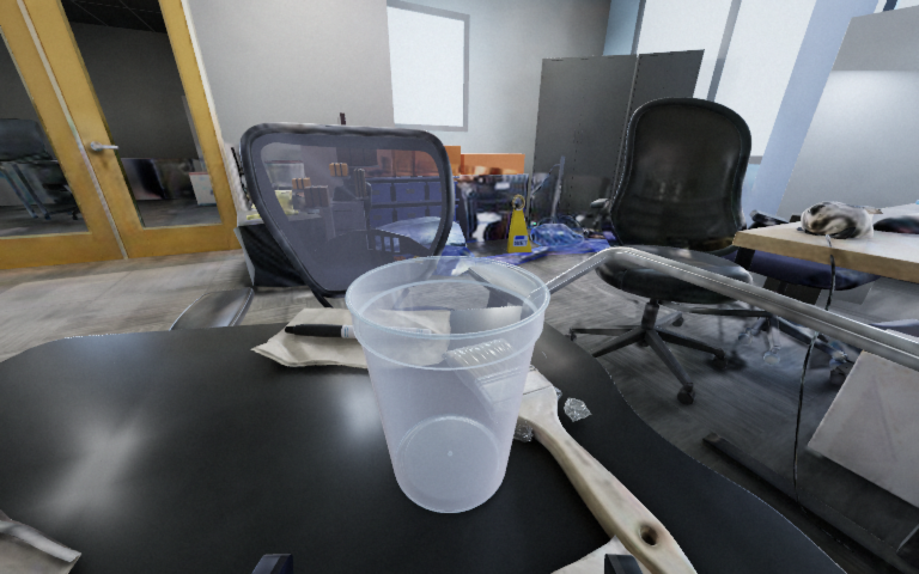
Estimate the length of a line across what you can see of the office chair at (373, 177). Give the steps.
Real size ≈ 49.9 cm
Opposite edges: (268, 229), (442, 144)
Size in the image = √((442 − 268)² + (229 − 144)²) = 194 px
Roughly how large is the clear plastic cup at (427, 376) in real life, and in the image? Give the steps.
Real size ≈ 12.8 cm
Opposite edges: (399, 485), (458, 256)
Size in the image = √((458 − 399)² + (485 − 256)²) = 236 px
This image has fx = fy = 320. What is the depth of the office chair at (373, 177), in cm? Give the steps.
Distance from the camera = focal length × real size / size in the image = 320 × 49.9 / 194 = 82.3 cm
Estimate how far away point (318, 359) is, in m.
0.27
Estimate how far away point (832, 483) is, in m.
0.94
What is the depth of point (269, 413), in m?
0.23
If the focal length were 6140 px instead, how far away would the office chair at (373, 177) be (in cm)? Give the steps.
Distance from the camera = focal length × real size / size in the image = 6140 × 49.9 / 194 = 1579.3 cm
